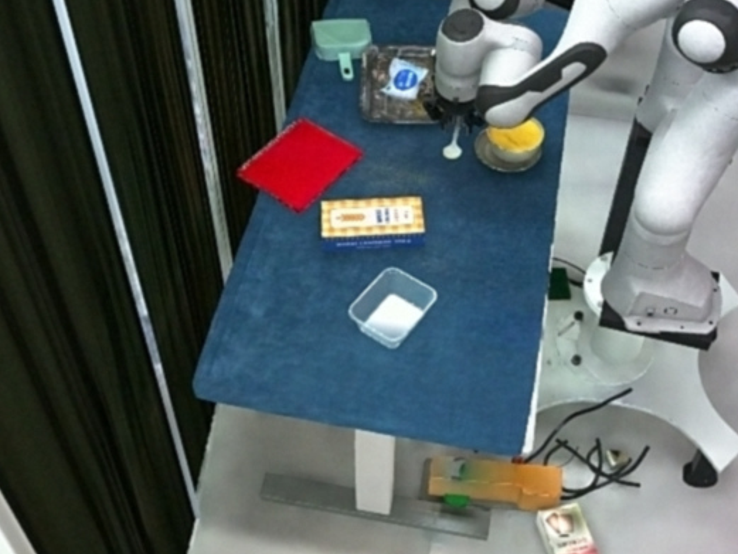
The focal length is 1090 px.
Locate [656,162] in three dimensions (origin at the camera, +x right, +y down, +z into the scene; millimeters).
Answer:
(460, -184, 1752)

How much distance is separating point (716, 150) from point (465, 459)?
44.57 inches

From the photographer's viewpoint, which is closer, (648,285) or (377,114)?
(648,285)

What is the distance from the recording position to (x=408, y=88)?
7.994 ft

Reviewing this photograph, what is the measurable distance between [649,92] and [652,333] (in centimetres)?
57.8

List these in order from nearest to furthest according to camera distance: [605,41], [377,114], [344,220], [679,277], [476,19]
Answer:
[605,41] < [476,19] < [679,277] < [344,220] < [377,114]

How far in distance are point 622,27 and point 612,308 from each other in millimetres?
604

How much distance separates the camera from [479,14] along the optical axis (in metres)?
1.805

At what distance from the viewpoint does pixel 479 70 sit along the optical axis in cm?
187.8

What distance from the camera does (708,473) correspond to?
2.578m

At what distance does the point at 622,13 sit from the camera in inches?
63.82

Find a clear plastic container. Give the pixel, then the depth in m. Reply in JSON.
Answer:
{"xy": [383, 298], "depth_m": 2.099}

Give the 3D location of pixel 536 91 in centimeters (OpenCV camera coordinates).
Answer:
(26.8, -29.8, 175.1)

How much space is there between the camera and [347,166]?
7.595 ft

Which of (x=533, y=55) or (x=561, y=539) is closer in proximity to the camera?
(x=533, y=55)

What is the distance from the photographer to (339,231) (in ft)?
7.026

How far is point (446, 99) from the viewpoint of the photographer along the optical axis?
1.966m

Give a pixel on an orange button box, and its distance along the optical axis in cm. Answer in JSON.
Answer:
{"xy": [470, 488], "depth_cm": 257.8}

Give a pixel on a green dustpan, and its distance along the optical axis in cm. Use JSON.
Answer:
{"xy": [333, 37], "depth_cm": 254.2}

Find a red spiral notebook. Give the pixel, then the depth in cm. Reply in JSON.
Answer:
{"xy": [299, 179], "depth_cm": 228.4}

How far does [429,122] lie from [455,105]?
1.342 feet
